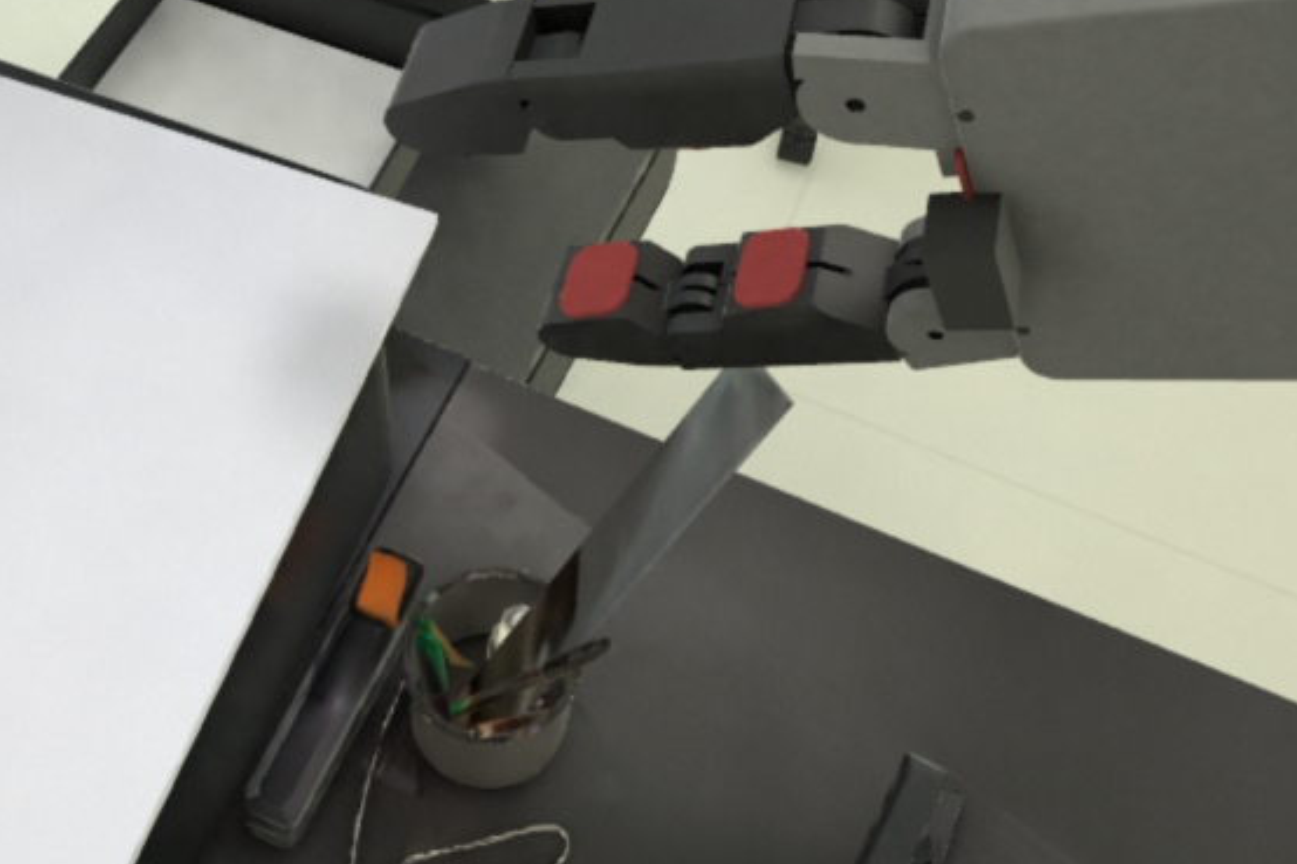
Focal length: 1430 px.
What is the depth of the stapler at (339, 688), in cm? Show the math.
Physical size ≈ 16.0 cm
Endpoints: (261, 837), (410, 555)
Size in pixels = √((410 - 261)² + (837 - 555)²) = 319 px
Depth = focal length · physical size / size in pixels = 1430 · 16.0 / 319 = 71.7 cm
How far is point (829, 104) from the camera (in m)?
0.41
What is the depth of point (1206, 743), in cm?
82.5
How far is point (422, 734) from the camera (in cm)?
73.8
